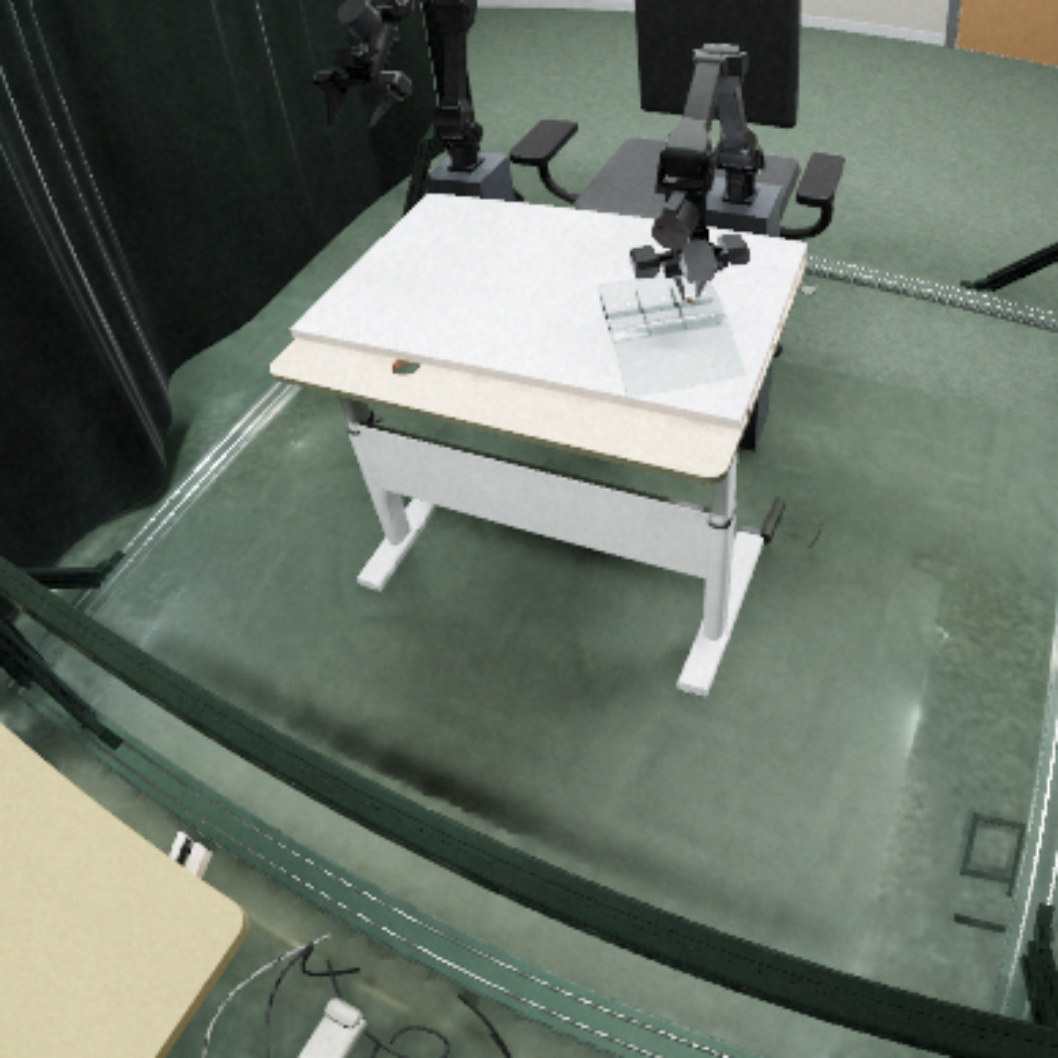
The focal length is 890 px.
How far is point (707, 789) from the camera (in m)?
1.463
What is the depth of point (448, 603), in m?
1.816
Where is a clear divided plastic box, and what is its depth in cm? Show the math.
Pixel: (693, 344)
Edge pixels: (613, 344), (727, 317)
Span in the image = sqrt((727 - 613)^2 + (344 - 317)^2) = 117 px
Physical span: about 18.3 cm
Distance from the camera = focal length * physical span / span in the image = 890 * 18.3 / 117 = 139.2 cm
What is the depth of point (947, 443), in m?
2.006
